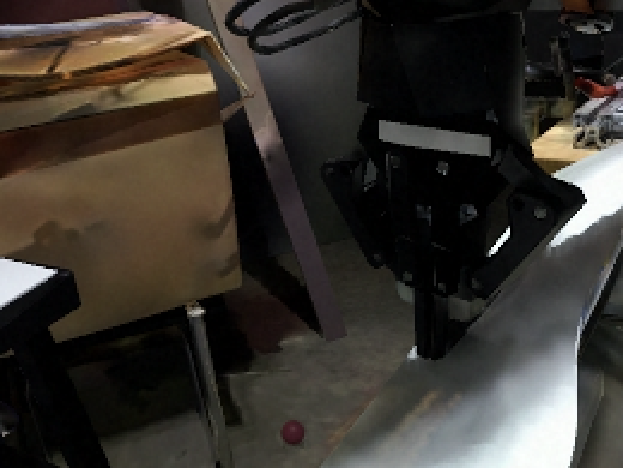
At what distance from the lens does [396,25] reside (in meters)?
0.291

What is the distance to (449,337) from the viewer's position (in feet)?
1.174

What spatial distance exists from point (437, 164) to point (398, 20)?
0.208ft

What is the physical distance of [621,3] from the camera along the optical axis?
0.343 meters

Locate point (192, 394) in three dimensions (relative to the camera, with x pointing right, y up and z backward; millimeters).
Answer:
(-234, -318, -1489)

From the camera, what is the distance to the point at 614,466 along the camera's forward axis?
33.4cm

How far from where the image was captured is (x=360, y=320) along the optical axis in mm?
2142

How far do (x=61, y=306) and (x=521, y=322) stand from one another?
71.7cm

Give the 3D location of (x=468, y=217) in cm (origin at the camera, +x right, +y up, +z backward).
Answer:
(7.0, 0.7, -33.7)

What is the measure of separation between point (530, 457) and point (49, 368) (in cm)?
79.6

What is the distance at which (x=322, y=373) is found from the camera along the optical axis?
1.915 m

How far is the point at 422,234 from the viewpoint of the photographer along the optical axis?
1.143 ft

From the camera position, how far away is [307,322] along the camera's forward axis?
7.097 ft

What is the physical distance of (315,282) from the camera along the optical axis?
1975 mm

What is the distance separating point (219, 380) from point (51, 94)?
0.952 m

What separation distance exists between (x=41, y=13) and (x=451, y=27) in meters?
1.501

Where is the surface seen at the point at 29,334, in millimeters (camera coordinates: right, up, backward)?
(-331, -119, -890)
